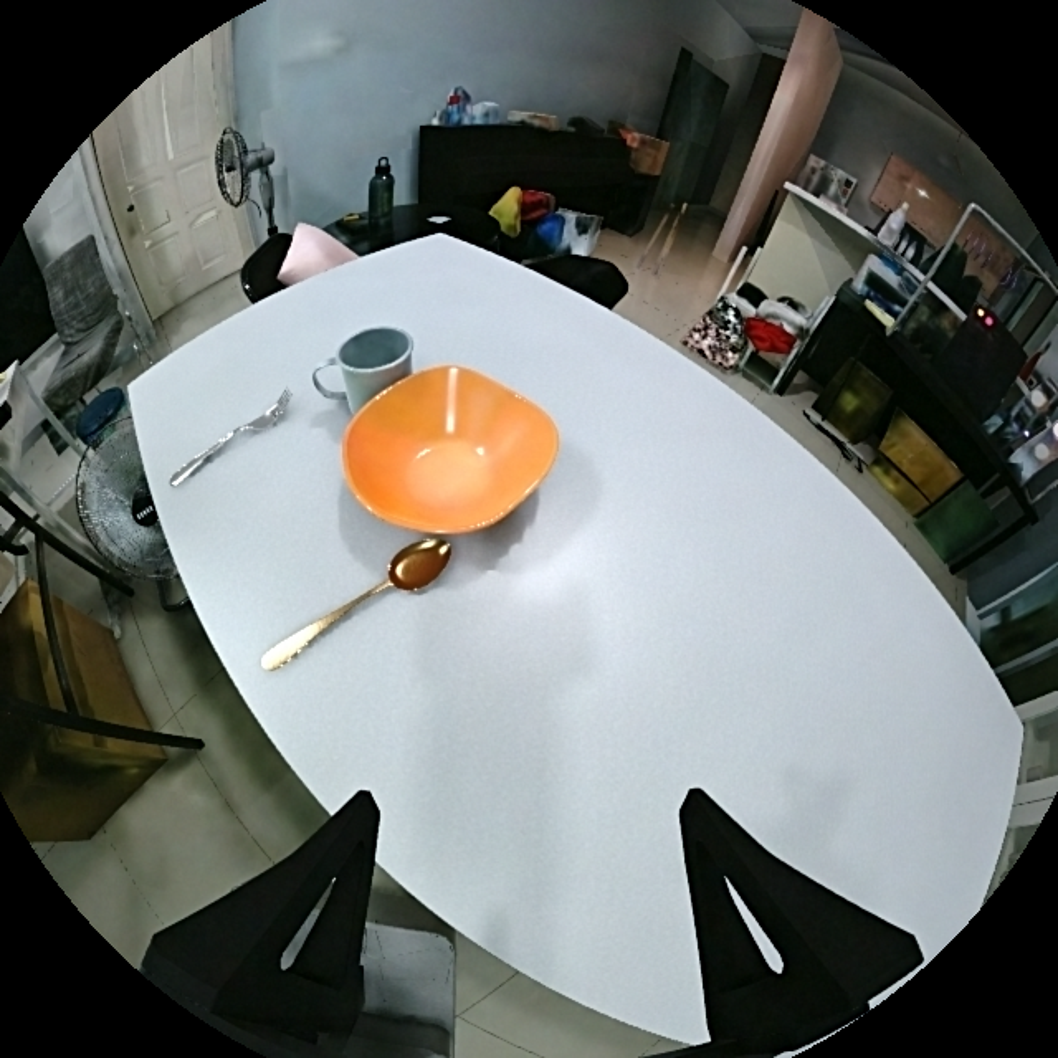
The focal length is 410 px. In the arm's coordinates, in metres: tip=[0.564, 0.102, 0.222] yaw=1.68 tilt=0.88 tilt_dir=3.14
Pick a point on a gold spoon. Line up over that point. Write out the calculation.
Gold spoon: at (428, 561)
Spot straight below the gripper: (491, 766)
Error right in the image ≈ -0.062 m
Error up in the image ≈ 0.178 m
Image right, in the arm's axes = (cos(yaw), sin(yaw)) = (cos(1.68), sin(1.68)) = (-0.109, 0.994)
Image up, in the arm's axes = (-sin(yaw), cos(yaw)) = (-0.994, -0.109)
Move = error right * image right + error up * image up = -0.062 * (-0.109, 0.994) + 0.178 * (-0.994, -0.109) = (-0.170, -0.081) m
Goal = tip + move = (0.564, 0.102) + (-0.170, -0.081) = (0.394, 0.021) m
Length of the move = sqrt((-0.170)^2 + (-0.081)^2) = 0.188 m
Already lined up (within 0.02 m)? 0.188 >= 0.02, so no
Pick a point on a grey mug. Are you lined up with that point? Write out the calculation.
Grey mug: at (372, 371)
Spot straight below the gripper: (491, 766)
Error right in the image ≈ -0.138 m
Error up in the image ≈ 0.343 m
Image right, in the arm's axes = (cos(yaw), sin(yaw)) = (cos(1.68), sin(1.68)) = (-0.109, 0.994)
Image up, in the arm's axes = (-sin(yaw), cos(yaw)) = (-0.994, -0.109)
Move = error right * image right + error up * image up = -0.138 * (-0.109, 0.994) + 0.343 * (-0.994, -0.109) = (-0.326, -0.175) m
Goal = tip + move = (0.564, 0.102) + (-0.326, -0.175) = (0.238, -0.073) m
Length of the move = sqrt((-0.326)^2 + (-0.175)^2) = 0.370 m
Lined up (within 0.02 m)? 0.370 >= 0.02, so no
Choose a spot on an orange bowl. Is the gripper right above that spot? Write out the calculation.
Orange bowl: at (452, 481)
Spot straight below the gripper: (491, 766)
Error right in the image ≈ -0.049 m
Error up in the image ≈ 0.267 m
Image right, in the arm's axes = (cos(yaw), sin(yaw)) = (cos(1.68), sin(1.68)) = (-0.109, 0.994)
Image up, in the arm's axes = (-sin(yaw), cos(yaw)) = (-0.994, -0.109)
Move = error right * image right + error up * image up = -0.049 * (-0.109, 0.994) + 0.267 * (-0.994, -0.109) = (-0.260, -0.078) m
Goal = tip + move = (0.564, 0.102) + (-0.260, -0.078) = (0.304, 0.024) m
Length of the move = sqrt((-0.260)^2 + (-0.078)^2) = 0.271 m
Lined up (within 0.02 m)? 0.271 >= 0.02, so no
